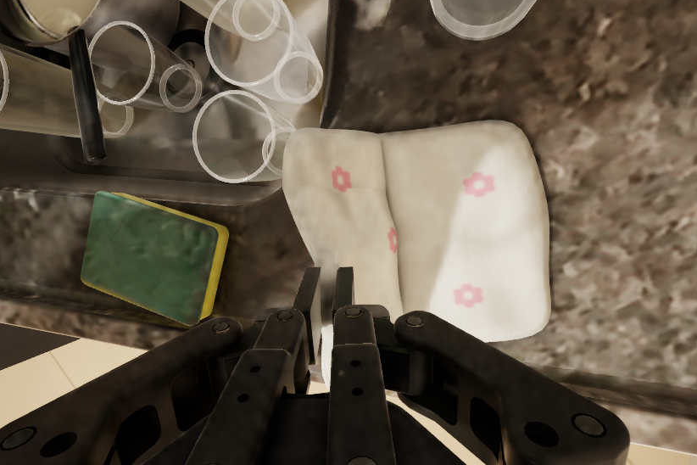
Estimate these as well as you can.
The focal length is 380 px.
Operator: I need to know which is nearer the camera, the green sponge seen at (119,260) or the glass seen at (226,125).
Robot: Closer: the green sponge
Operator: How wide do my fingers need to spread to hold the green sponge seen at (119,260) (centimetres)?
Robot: My estimate is 7.9 cm.
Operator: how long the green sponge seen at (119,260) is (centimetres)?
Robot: Somewhere around 11.2 cm.
